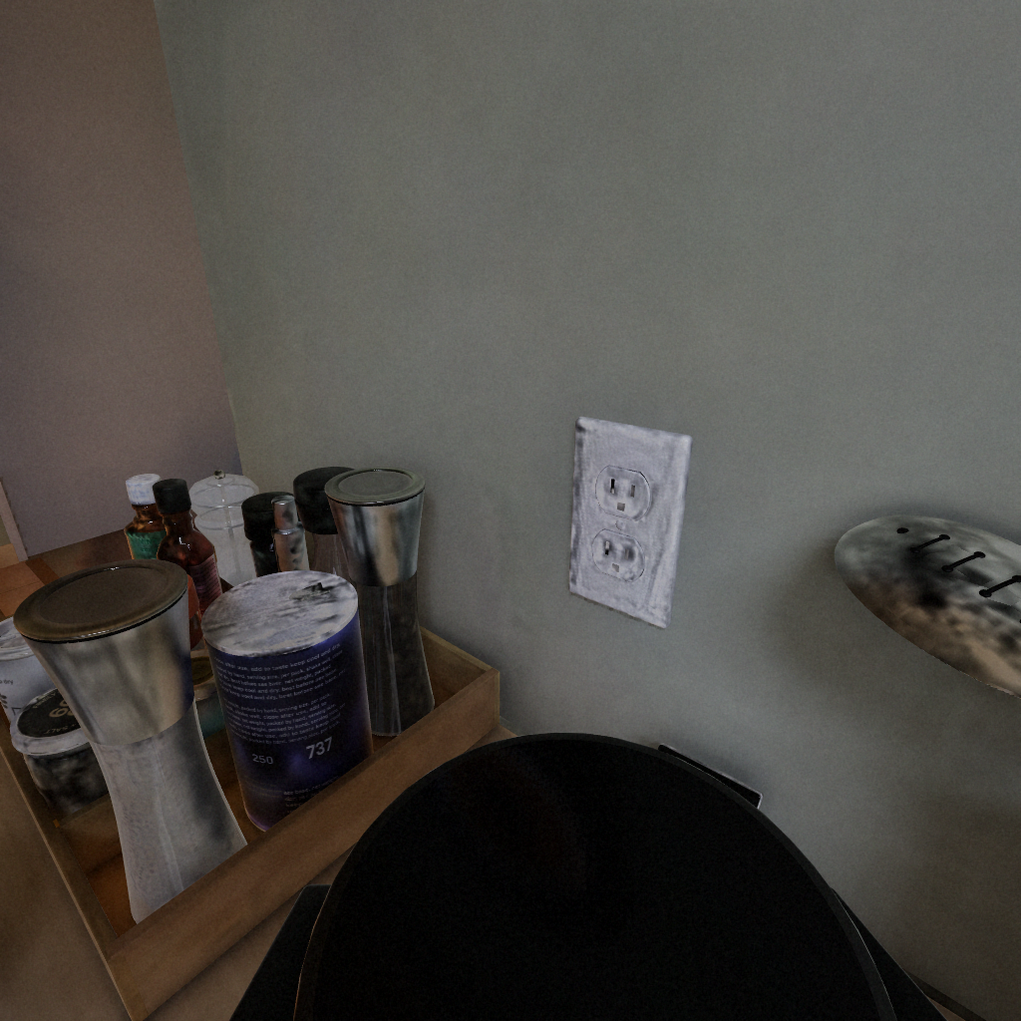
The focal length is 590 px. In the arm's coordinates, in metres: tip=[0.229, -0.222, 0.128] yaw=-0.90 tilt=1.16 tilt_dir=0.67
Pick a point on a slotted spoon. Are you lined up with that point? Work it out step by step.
Slotted spoon: at (936, 601)
Spot straight below the gripper: below the image
Offset right in the image ≈ 0.134 m
Offset up in the image ≈ 0.122 m
Image right, in the arm's axes = (cos(yaw), sin(yaw)) = (cos(-0.90), sin(-0.90)) = (0.622, -0.783)
Image up, in the arm's axes = (-sin(yaw), cos(yaw)) = (0.783, 0.622)
Move = offset right × image right + offset up × image up = 0.134 × (0.622, -0.783) + 0.122 × (0.783, 0.622) = (0.179, -0.029) m
New position = tip + move = (0.229, -0.222) + (0.179, -0.029) = (0.408, -0.251) m
Length of the move = √(0.179² + (-0.029)²) = 0.181 m
Lined up (within 0.02 m)? 0.181 ≥ 0.02, so no
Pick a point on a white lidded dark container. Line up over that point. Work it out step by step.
White lidded dark container: at (278, 693)
Spot straight below the gripper: below the image
Offset right in the image ≈ -0.130 m
Offset up in the image ≈ 0.206 m
Image right, in the arm's axes = (cos(yaw), sin(yaw)) = (cos(-0.90), sin(-0.90)) = (0.622, -0.783)
Image up, in the arm's axes = (-sin(yaw), cos(yaw)) = (0.783, 0.622)
Move = offset right × image right + offset up × image up = -0.130 × (0.622, -0.783) + 0.206 × (0.783, 0.622) = (0.080, 0.230) m
New position = tip + move = (0.229, -0.222) + (0.080, 0.230) = (0.309, 0.008) m
Length of the move = √(0.080² + 0.230²) = 0.244 m
Lined up to begin with (within 0.02 m)? 0.244 ≥ 0.02, so no
